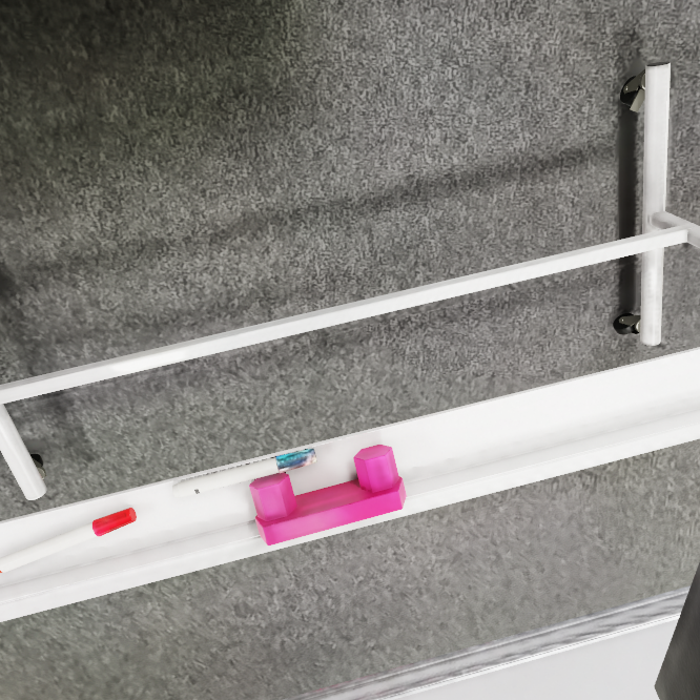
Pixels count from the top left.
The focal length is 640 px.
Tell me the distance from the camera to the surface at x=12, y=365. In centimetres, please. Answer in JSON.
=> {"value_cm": 123.2}
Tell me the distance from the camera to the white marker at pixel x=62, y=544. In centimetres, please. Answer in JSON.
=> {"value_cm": 60.5}
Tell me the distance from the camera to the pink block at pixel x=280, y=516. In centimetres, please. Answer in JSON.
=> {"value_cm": 59.7}
